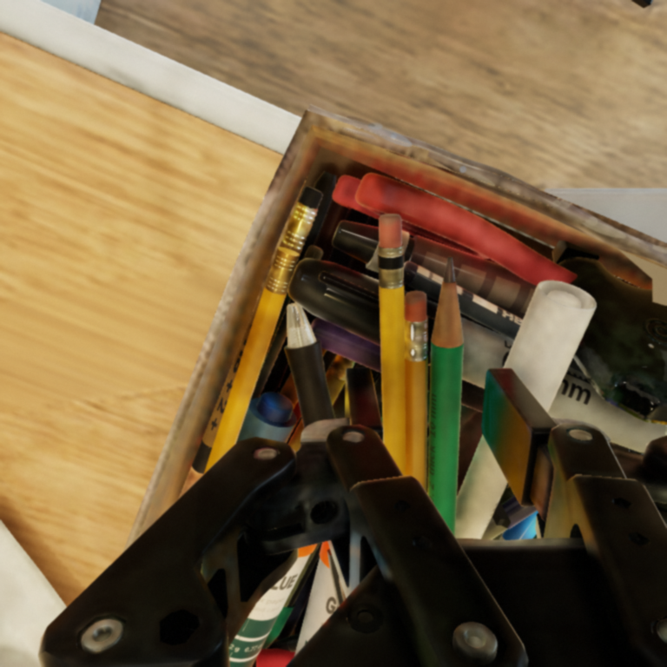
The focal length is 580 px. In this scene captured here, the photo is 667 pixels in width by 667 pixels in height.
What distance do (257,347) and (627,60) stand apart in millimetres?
978

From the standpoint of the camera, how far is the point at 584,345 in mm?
179

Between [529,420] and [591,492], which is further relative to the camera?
[529,420]

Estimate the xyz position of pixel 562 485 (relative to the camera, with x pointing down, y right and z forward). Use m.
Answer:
(0.029, 0.044, 0.111)

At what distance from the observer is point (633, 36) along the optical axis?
35.57 inches

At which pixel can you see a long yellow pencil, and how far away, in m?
[389, 300], 0.169 m

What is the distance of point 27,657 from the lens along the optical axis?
258mm

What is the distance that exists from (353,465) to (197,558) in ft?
0.114

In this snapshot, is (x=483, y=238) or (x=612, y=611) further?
(x=483, y=238)

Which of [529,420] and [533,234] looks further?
[533,234]

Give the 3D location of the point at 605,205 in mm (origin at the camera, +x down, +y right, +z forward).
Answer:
(-163, 346, 732)

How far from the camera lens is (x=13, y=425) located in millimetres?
267

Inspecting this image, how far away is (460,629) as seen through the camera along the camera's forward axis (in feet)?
0.228

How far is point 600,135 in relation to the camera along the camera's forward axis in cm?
94.1

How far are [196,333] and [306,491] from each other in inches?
6.10

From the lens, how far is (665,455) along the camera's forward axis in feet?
0.383

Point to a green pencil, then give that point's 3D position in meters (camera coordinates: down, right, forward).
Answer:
[450, 379], at (0.014, 0.036, 0.176)

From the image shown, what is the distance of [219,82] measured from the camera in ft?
0.778

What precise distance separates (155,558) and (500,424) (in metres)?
0.098
